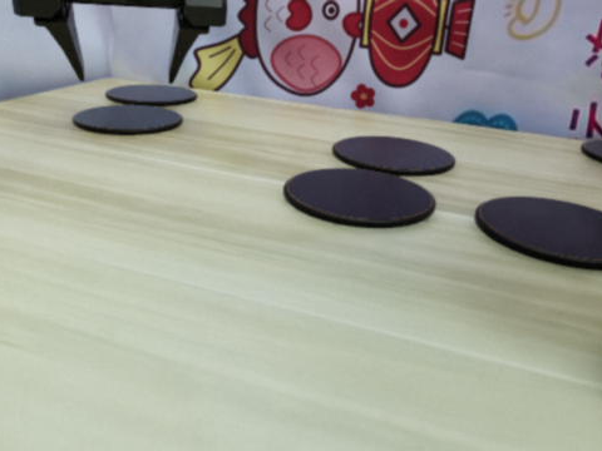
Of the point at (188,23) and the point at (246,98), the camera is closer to the point at (188,23).
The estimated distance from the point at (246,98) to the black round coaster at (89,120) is 23cm.
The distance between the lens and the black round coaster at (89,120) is 56cm.
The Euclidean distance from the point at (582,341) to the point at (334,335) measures 12cm.
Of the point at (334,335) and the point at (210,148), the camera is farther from the point at (210,148).
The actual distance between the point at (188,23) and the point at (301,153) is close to 17cm.
